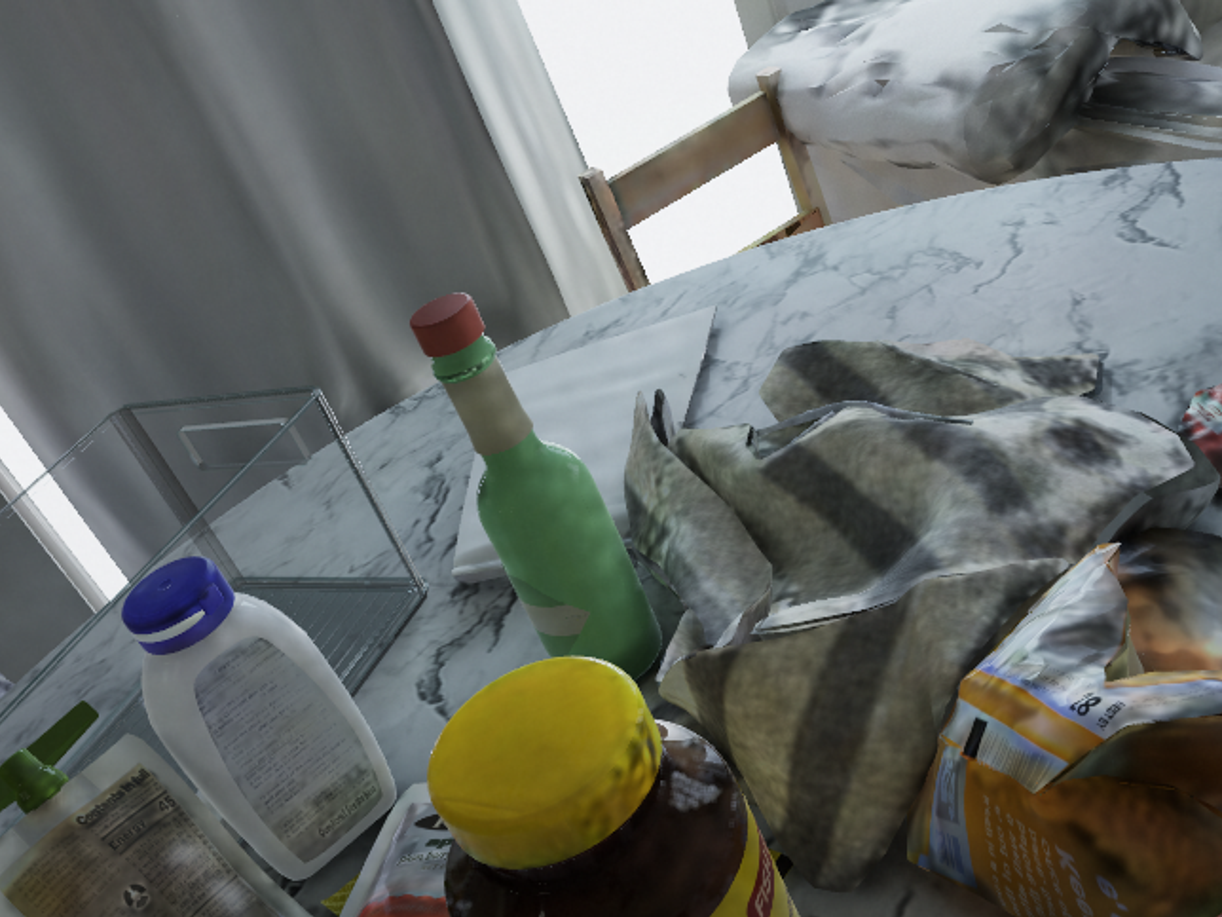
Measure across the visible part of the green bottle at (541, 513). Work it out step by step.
Real span ≈ 4.9 cm
Edge pixels: (489, 540), (597, 486)
Apparent span = √((597 - 489)² + (540 - 486)²) = 121 px
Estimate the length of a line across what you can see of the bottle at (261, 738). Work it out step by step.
Real span ≈ 6.7 cm
Edge pixels: (197, 787), (339, 680)
Apparent span = √((339 - 197)² + (787 - 680)²) = 178 px
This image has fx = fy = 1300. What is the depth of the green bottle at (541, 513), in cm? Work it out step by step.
Distance from the camera = focal length · real span / apparent span = 1300 · 4.9 / 121 = 52.6 cm
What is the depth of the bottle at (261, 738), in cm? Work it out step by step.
Distance from the camera = focal length · real span / apparent span = 1300 · 6.7 / 178 = 48.9 cm
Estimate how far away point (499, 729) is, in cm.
31.3
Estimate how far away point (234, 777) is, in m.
0.501
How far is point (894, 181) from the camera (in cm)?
174.1
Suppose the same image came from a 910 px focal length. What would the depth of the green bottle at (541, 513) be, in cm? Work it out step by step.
Distance from the camera = focal length · real span / apparent span = 910 · 4.9 / 121 = 36.9 cm
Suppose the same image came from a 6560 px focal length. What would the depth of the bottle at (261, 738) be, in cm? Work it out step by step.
Distance from the camera = focal length · real span / apparent span = 6560 · 6.7 / 178 = 246.9 cm
